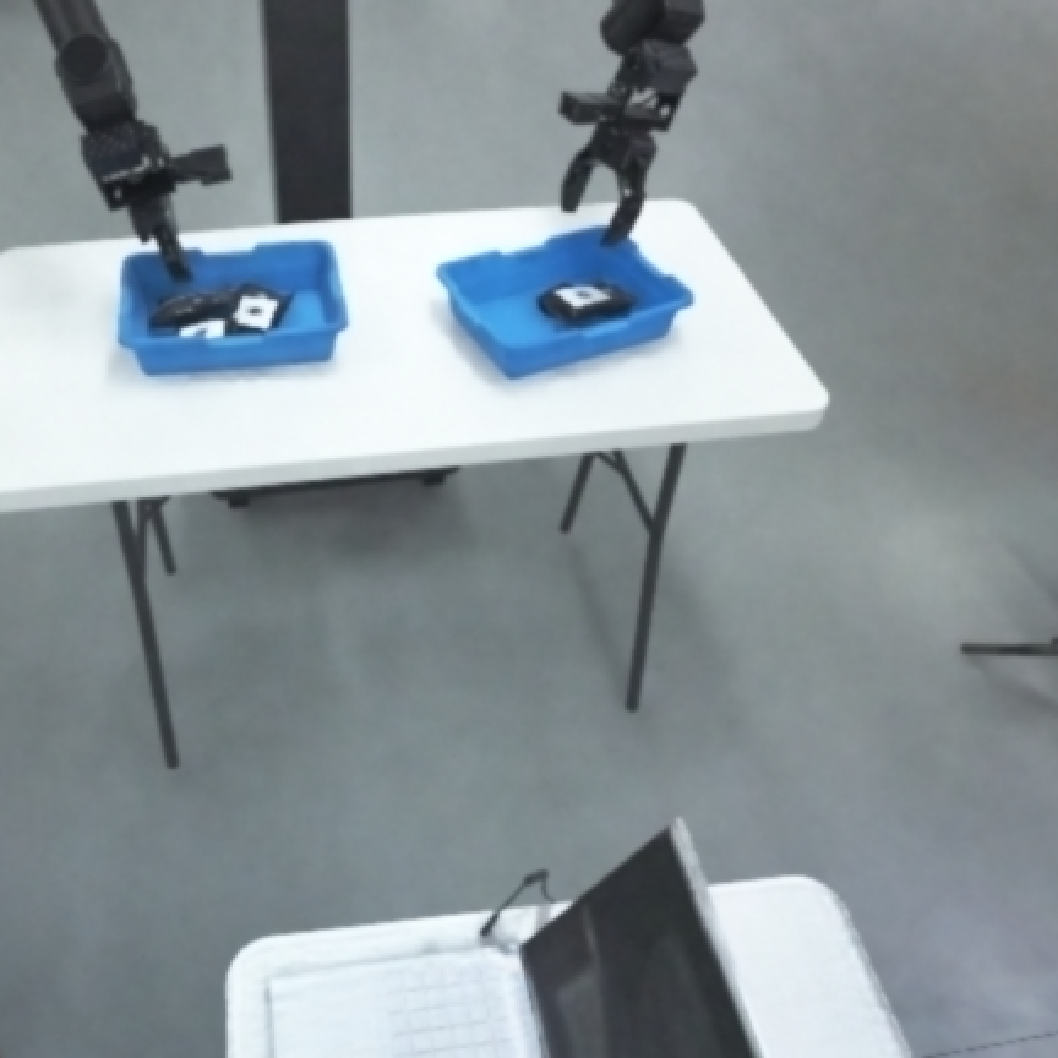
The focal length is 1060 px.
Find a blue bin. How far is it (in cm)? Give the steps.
Pixel: (491, 312)
Endpoints: (462, 325), (660, 270)
Size in the image = √((660 - 462)² + (325 - 270)²) = 205 px
Physical size ≈ 31.6 cm
Distance = focal length · physical size / size in the image = 1060 · 31.6 / 205 = 163.4 cm
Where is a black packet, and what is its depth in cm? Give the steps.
Pixel: (167, 312)
Endpoints: (154, 314), (236, 299)
Size in the image = √((236 - 154)² + (314 - 299)²) = 83 px
Physical size ≈ 12.7 cm
Distance = focal length · physical size / size in the image = 1060 · 12.7 / 83 = 162.2 cm
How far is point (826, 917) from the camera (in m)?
1.017
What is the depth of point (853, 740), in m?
1.993
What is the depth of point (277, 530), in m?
2.364
